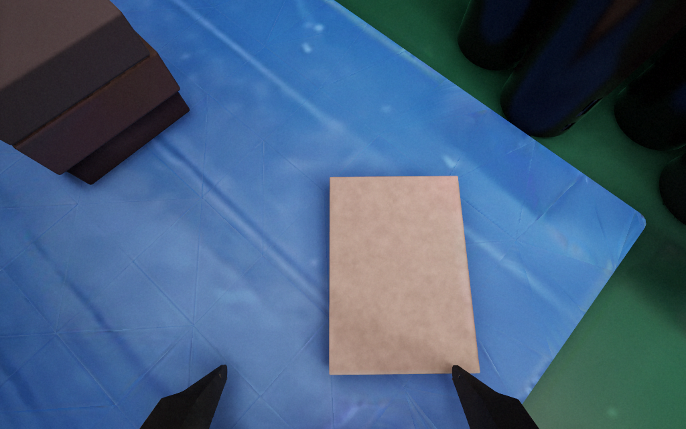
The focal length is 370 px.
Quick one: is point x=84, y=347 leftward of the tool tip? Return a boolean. true
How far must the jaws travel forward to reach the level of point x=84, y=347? Approx. 1.8 centimetres.
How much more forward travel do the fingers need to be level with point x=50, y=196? Point x=50, y=196 is 5.3 centimetres ahead.
